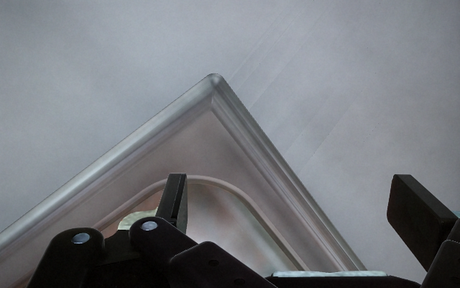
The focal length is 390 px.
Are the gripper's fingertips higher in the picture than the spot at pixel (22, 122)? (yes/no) No.
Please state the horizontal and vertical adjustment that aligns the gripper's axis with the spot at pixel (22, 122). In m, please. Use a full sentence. The planar move that aligns the end effector with the spot at pixel (22, 122) is 0.147 meters left and 0.006 meters up.
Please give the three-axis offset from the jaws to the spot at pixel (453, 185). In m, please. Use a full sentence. To land the fingertips on the spot at pixel (453, 185), translate the gripper 0.126 meters right, 0.039 meters down and 0.072 meters forward.
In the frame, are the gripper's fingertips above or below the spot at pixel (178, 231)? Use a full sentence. The gripper's fingertips appear above the spot at pixel (178, 231) in the frame.
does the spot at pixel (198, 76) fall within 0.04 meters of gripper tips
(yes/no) no
